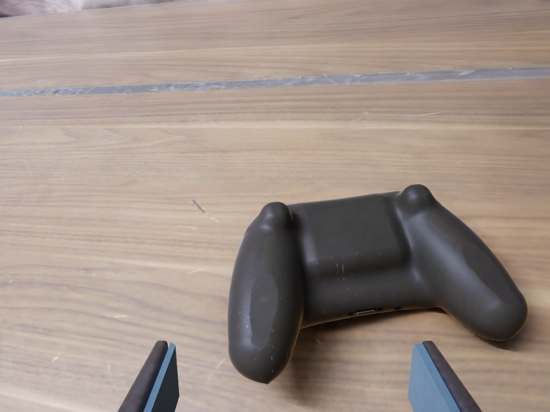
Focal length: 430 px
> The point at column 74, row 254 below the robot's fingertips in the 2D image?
No.
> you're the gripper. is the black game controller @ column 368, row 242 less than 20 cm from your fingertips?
Yes.
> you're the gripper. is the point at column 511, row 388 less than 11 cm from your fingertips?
No.
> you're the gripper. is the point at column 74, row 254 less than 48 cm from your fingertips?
Yes.
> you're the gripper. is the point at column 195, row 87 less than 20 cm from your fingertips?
No.
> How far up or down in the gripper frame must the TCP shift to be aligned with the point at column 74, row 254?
Down: 4.1 cm.
